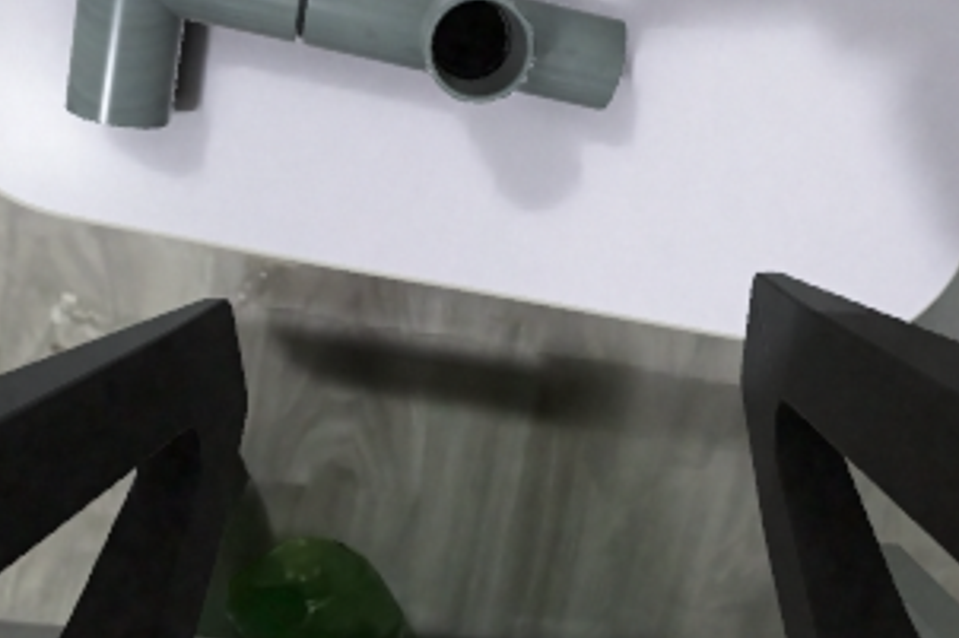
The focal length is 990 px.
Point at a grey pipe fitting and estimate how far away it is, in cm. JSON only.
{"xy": [528, 55], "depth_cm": 28.2}
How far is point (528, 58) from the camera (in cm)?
28.3
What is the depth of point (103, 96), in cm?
30.3
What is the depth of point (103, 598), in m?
0.085
